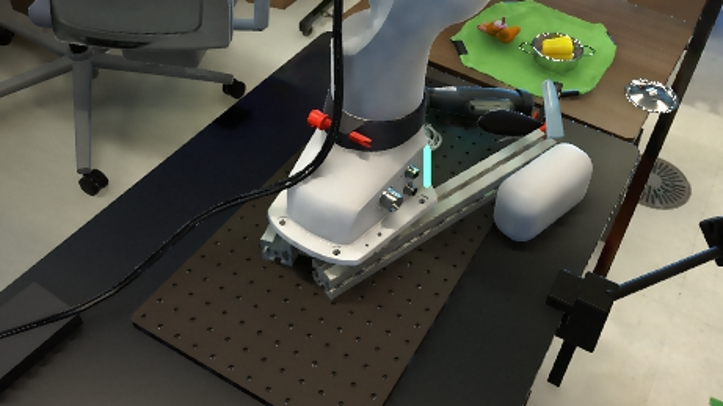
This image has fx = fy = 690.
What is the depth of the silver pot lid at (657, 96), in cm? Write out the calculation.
Physical size ≈ 9.8 cm
Edges: (625, 96), (677, 96)
Size in the image = 677 − 625 = 52 px
Distance from the camera = focal length × physical size ÷ size in the image = 690 × 9.8 ÷ 52 = 130.0 cm
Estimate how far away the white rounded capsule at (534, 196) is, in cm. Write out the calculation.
Physical size ≈ 15.8 cm
Edges: (497, 226), (587, 155)
Size in the image = √((587 − 497)² + (226 − 155)²) = 115 px
Distance from the camera = focal length × physical size ÷ size in the image = 690 × 15.8 ÷ 115 = 94.8 cm
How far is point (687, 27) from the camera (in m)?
1.471
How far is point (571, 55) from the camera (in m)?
1.310
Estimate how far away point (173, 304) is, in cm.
81.8
